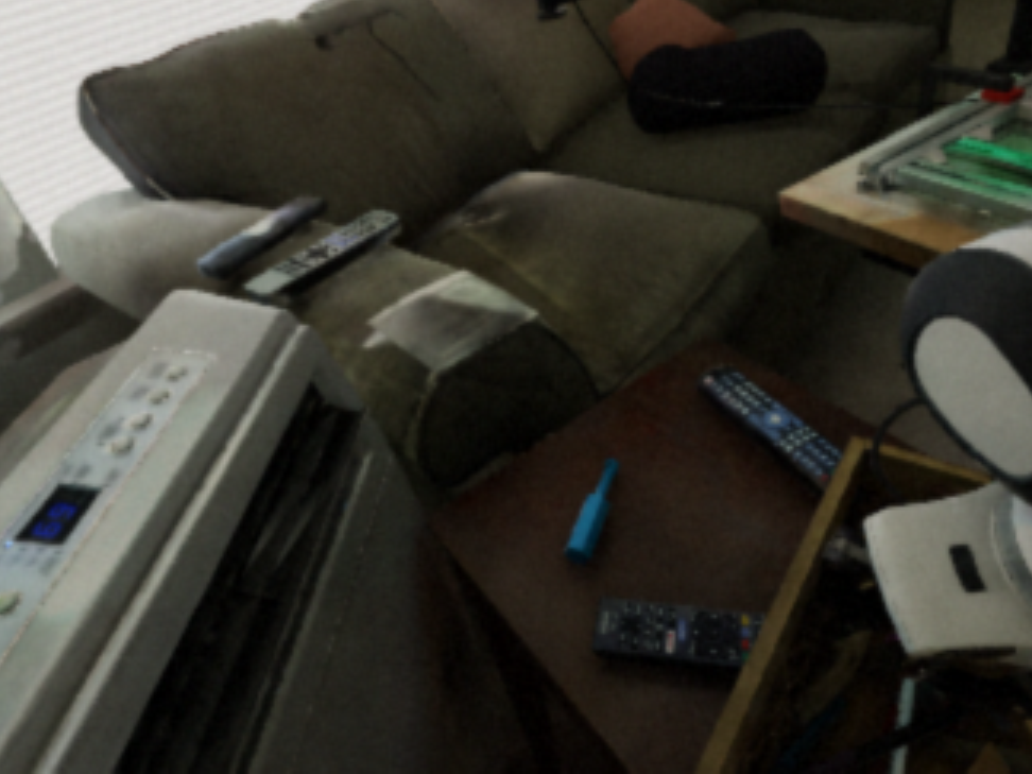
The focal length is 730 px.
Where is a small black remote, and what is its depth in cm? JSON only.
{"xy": [629, 619], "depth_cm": 56.3}
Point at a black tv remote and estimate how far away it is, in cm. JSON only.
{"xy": [775, 422], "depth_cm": 69.2}
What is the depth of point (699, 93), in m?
1.560
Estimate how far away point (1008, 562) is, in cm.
32.1
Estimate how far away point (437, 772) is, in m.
0.679
